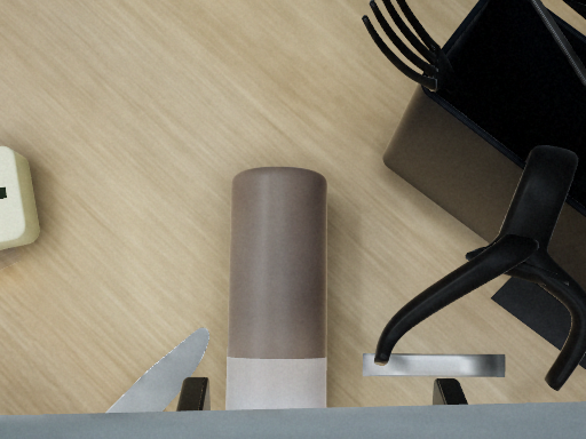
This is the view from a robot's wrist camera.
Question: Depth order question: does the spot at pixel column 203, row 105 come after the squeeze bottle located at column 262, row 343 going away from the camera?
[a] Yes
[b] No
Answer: [a] Yes

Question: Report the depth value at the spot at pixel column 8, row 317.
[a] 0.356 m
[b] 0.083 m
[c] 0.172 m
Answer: [a] 0.356 m

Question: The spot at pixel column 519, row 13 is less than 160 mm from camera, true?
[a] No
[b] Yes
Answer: [a] No

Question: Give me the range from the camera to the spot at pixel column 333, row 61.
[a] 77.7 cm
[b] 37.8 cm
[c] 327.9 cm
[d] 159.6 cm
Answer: [b] 37.8 cm

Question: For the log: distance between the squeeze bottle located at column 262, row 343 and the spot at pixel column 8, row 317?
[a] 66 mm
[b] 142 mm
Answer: [b] 142 mm

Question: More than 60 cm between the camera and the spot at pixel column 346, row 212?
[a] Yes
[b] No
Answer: [b] No

